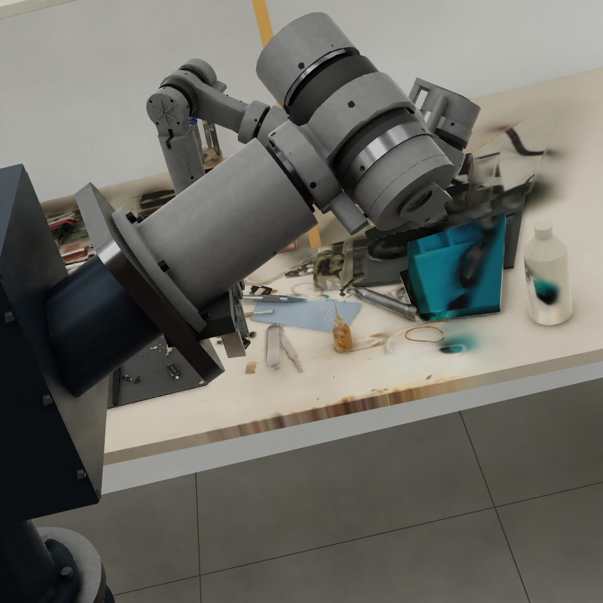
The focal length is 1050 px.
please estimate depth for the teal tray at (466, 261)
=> Approximately 1.45 metres.
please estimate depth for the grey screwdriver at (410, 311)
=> Approximately 1.40 metres.
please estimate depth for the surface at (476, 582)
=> Approximately 1.94 metres.
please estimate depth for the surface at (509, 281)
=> Approximately 1.43 metres.
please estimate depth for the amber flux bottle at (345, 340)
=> Approximately 1.37 metres.
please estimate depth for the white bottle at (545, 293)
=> Approximately 1.31 metres.
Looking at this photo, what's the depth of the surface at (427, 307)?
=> Close to 1.39 metres.
